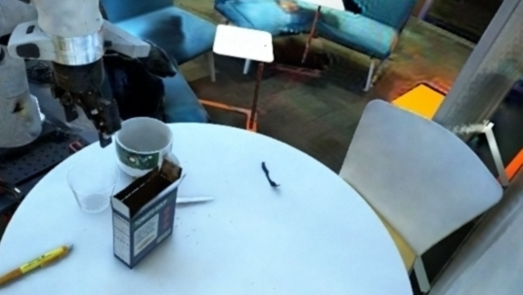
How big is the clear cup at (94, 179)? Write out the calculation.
Real span ~ 10.0 cm
Endpoints: (83, 159), (108, 205)
Apparent span = sqrt((108 - 83)**2 + (205 - 159)**2) = 52 px
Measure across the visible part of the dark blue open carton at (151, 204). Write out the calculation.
Real span ~ 16.5 cm
Endpoints: (113, 239), (186, 173)
Apparent span = sqrt((186 - 113)**2 + (239 - 173)**2) = 98 px
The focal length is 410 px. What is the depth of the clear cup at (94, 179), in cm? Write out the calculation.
Distance = focal length * real span / apparent span = 410 * 10.0 / 52 = 78.8 cm
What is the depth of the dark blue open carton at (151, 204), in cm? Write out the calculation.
Distance = focal length * real span / apparent span = 410 * 16.5 / 98 = 69.0 cm
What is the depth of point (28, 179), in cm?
102.2
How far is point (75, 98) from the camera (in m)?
0.678
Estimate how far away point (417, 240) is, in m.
1.261
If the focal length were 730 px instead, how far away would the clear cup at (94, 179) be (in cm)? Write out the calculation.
Distance = focal length * real span / apparent span = 730 * 10.0 / 52 = 140.4 cm
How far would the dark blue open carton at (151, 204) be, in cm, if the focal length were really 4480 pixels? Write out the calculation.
Distance = focal length * real span / apparent span = 4480 * 16.5 / 98 = 754.3 cm
